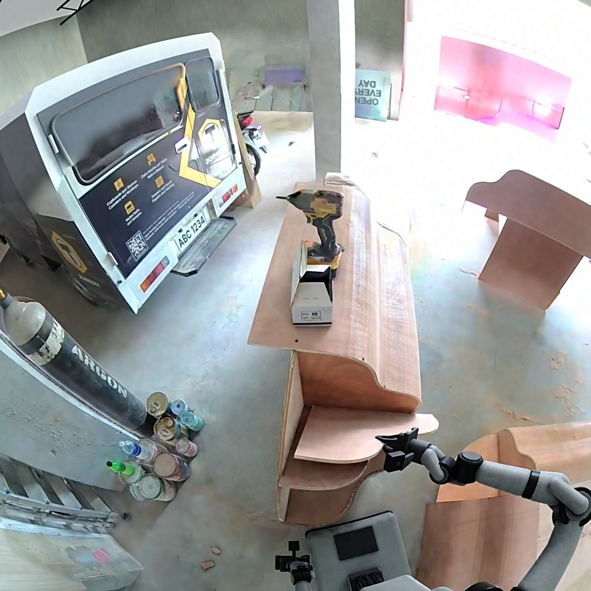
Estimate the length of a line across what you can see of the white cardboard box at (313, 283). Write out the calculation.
True span ≈ 9.8 cm
Endpoints: (291, 283), (331, 283)
Apparent span = 331 - 291 = 40 px
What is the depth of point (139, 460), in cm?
139.0
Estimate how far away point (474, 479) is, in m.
0.471
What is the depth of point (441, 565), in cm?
86.5
